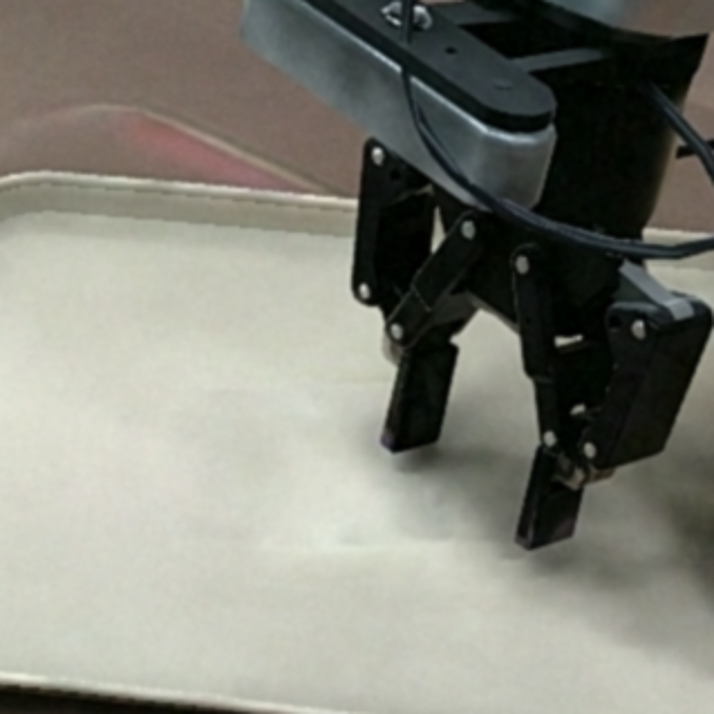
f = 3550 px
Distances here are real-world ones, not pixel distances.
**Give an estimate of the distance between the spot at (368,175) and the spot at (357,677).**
around 16.9 cm

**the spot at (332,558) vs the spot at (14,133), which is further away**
the spot at (14,133)

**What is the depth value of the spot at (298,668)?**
around 112.8 cm

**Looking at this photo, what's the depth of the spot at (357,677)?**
around 112.5 cm

